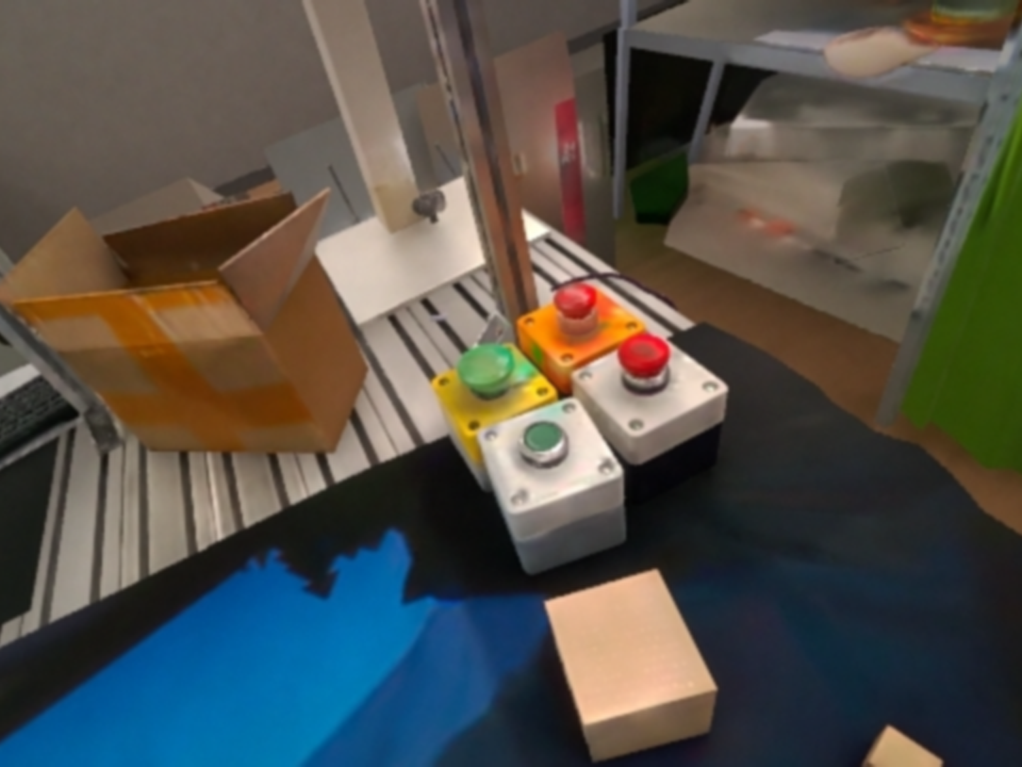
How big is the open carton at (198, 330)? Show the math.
True span ≈ 24.1 cm
Edge pixels: (45, 342), (344, 319)
Apparent span = sqrt((344 - 45)^2 + (342 - 319)^2) = 300 px
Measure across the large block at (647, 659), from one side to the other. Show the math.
True span ≈ 6.1 cm
Edge pixels: (568, 684), (695, 645)
Apparent span = sqrt((695 - 568)^2 + (684 - 645)^2) = 133 px
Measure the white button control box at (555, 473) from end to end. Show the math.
True span ≈ 9.6 cm
Edge pixels: (533, 411), (584, 555)
Apparent span = sqrt((584 - 533)^2 + (555 - 411)^2) = 153 px
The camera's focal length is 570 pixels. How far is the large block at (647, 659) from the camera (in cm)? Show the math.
Depth = focal length * true span / apparent span = 570 * 6.1 / 133 = 26.1 cm
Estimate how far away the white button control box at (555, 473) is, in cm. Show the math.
Depth = focal length * true span / apparent span = 570 * 9.6 / 153 = 35.8 cm
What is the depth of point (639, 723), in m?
0.26
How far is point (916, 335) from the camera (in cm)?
104.2
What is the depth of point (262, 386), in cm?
44.8
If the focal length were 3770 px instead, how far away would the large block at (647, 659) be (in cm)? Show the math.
Depth = focal length * true span / apparent span = 3770 * 6.1 / 133 = 172.9 cm
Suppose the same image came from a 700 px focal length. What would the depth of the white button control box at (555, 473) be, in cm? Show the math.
Depth = focal length * true span / apparent span = 700 * 9.6 / 153 = 43.9 cm
